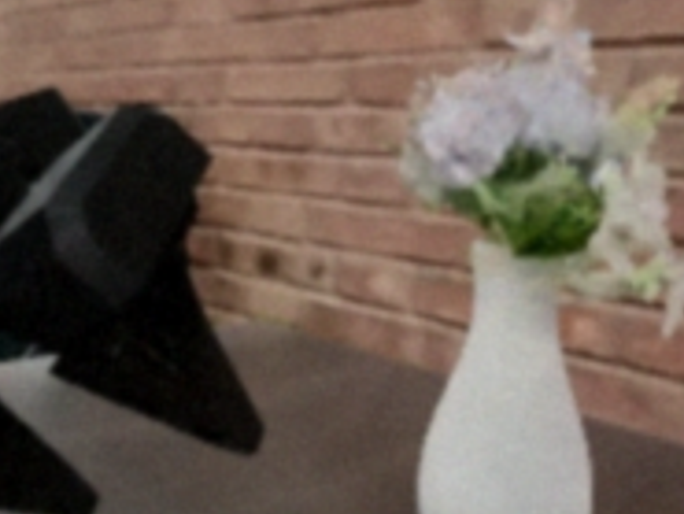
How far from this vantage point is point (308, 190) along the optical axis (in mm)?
1117

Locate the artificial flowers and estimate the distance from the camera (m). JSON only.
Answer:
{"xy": [545, 112], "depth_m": 0.419}

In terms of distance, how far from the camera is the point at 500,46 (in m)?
0.909

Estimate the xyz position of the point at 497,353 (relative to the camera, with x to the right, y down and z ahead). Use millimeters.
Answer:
(90, 56, 518)

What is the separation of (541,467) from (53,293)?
38.0 cm

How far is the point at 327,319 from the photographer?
1.105 meters

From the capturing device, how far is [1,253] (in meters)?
0.193

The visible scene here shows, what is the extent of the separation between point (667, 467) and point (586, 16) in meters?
0.423

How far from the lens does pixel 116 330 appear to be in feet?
0.645

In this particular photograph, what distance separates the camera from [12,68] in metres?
1.705

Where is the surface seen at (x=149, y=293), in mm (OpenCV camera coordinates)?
(-48, 9, 206)

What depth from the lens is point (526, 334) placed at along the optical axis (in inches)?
20.29

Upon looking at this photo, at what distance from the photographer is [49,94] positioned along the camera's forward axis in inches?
11.16

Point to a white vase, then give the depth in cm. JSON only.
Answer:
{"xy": [526, 501], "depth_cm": 50.2}
